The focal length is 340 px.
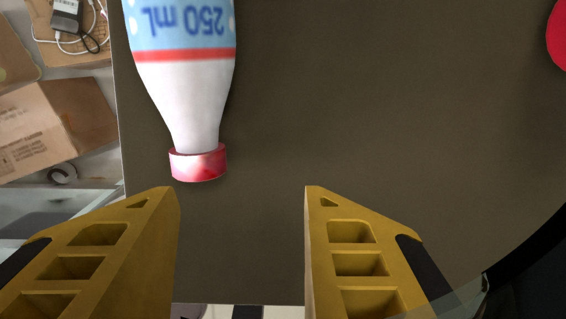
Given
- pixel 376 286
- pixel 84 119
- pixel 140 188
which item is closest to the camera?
pixel 376 286

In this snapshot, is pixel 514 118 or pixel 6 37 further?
pixel 6 37

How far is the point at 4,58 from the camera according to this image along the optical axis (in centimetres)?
97.5

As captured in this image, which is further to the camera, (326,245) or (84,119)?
(84,119)

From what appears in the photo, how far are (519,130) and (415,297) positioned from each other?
0.163 meters

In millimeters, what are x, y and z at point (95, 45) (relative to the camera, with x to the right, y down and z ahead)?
(-478, -291, 873)

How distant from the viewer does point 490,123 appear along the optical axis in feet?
0.595

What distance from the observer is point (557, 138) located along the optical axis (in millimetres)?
184

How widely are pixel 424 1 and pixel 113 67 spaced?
0.157m

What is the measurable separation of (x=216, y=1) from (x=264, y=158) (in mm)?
82

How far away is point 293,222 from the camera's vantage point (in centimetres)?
19.8

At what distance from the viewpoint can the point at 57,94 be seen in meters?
0.921

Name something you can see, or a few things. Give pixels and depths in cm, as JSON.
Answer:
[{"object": "power bank", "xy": [71, 11], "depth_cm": 83.2}, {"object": "bleach bottle", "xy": [177, 83], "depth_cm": 13.8}]

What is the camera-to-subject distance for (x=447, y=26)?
0.548 feet

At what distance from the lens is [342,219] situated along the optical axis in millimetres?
86

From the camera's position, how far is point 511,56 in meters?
0.171

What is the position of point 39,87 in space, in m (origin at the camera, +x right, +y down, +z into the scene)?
(-0.626, -0.184, 0.878)

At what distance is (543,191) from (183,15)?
0.208 metres
